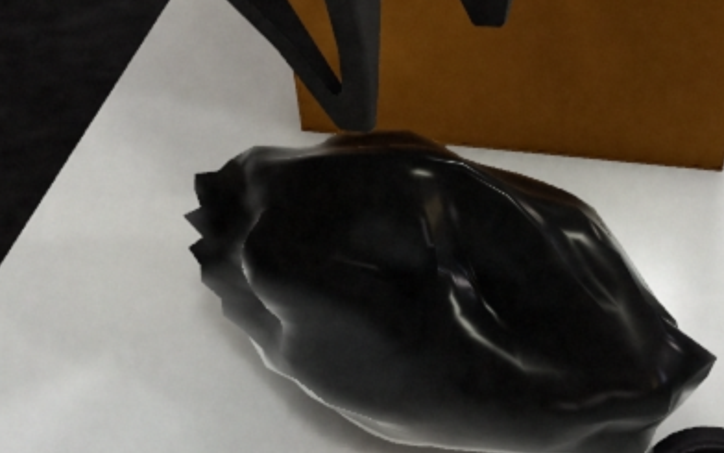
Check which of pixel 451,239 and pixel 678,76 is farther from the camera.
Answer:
pixel 678,76
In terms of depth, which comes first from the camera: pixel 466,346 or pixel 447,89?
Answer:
pixel 466,346
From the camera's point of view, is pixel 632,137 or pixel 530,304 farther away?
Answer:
pixel 632,137
